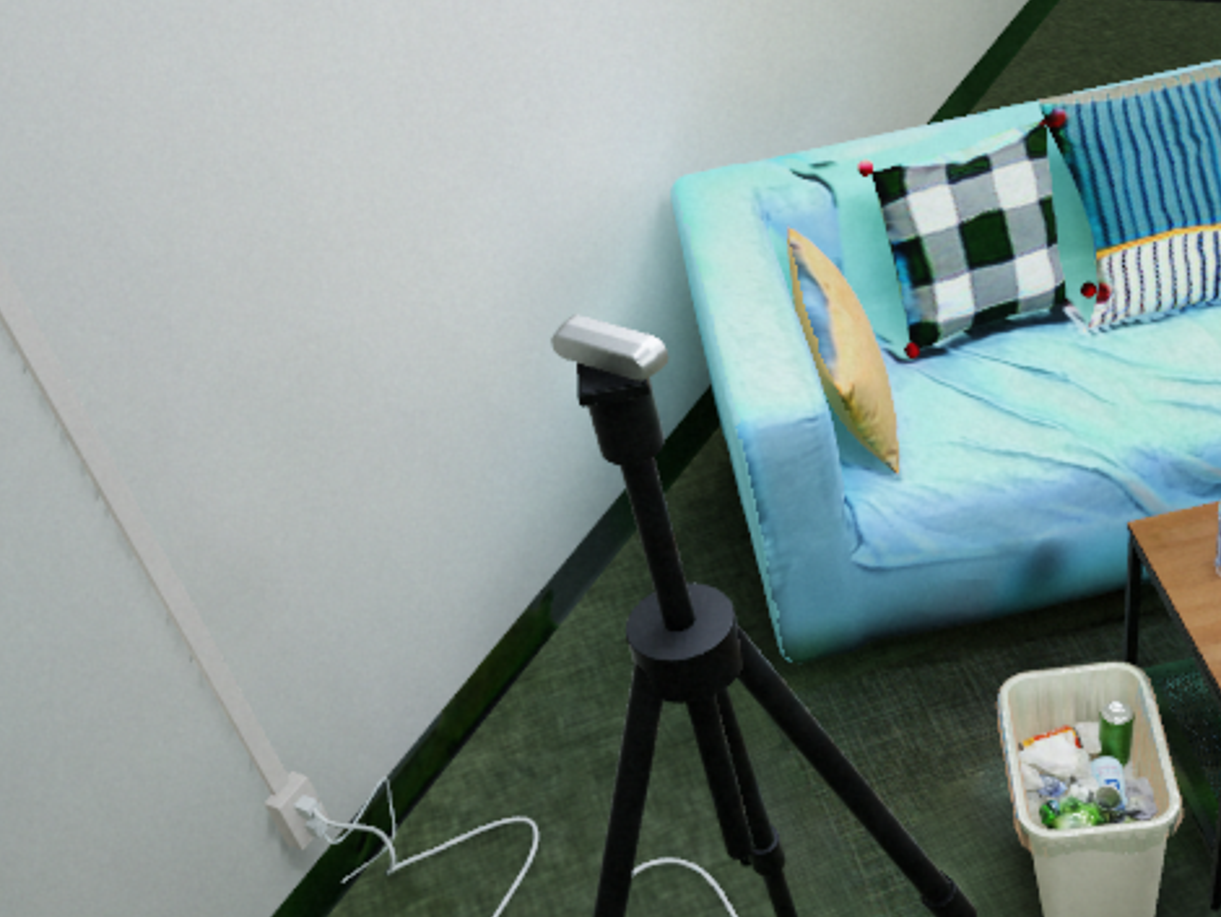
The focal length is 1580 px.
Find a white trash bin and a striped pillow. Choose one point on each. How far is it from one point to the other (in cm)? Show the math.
White trash bin: pixel (1115, 907), depth ~ 243.1 cm
Striped pillow: pixel (1209, 146), depth ~ 295.2 cm
Offset across the image ~ 134.9 cm
Depth offset = 295.2 - 243.1 = 52.1 cm
Distance = sqrt(offset across the image**2 + depth offset**2) = sqrt(134.9**2 + 52.1**2) = 144.6 cm
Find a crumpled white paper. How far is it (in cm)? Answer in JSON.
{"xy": [1032, 757], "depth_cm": 242.9}
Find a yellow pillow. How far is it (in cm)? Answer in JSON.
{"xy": [824, 320], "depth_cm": 280.1}
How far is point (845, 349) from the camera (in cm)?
274.6
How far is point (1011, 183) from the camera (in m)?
2.985
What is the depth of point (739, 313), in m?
2.825
